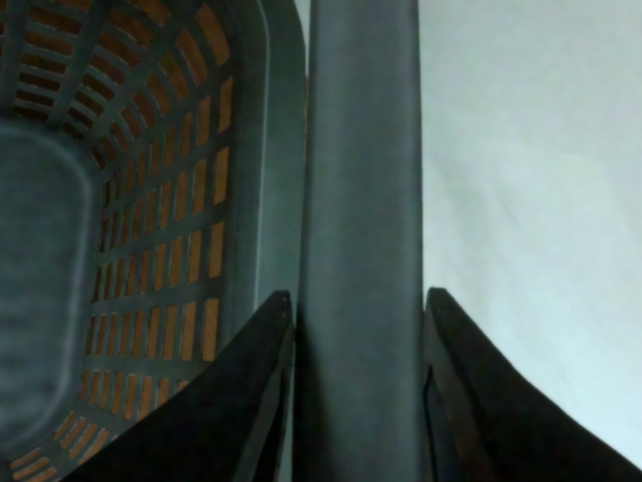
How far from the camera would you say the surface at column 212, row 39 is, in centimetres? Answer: Around 51.1 centimetres.
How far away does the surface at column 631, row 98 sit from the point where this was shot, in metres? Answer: Around 0.339 metres.
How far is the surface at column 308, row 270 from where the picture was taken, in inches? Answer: Around 4.1 inches.
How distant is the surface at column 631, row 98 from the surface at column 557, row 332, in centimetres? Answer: Around 23.1 centimetres.
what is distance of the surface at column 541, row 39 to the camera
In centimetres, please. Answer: Around 36.4 centimetres.
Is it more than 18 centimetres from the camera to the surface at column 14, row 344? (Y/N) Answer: Y.
